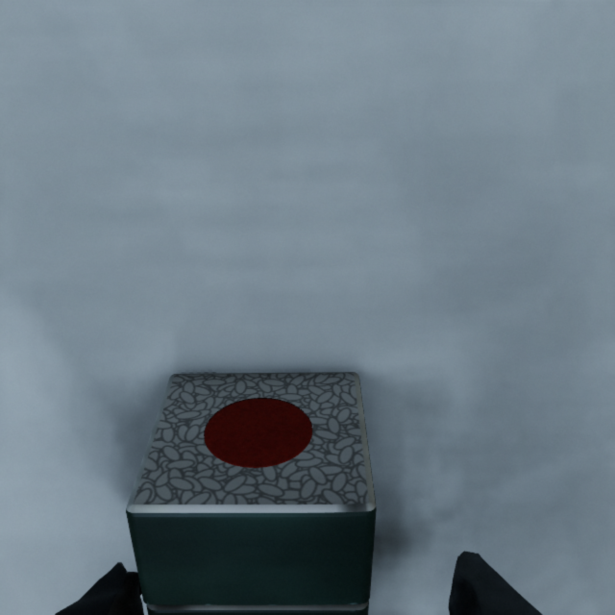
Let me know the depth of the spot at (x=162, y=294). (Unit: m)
0.116 m
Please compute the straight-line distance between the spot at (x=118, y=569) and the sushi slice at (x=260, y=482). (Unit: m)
0.051 m
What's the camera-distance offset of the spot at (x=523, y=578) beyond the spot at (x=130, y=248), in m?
0.045 m
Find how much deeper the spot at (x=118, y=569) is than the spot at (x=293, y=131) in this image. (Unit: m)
0.026 m
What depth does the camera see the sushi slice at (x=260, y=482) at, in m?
0.097 m
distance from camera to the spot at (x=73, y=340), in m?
0.121 m
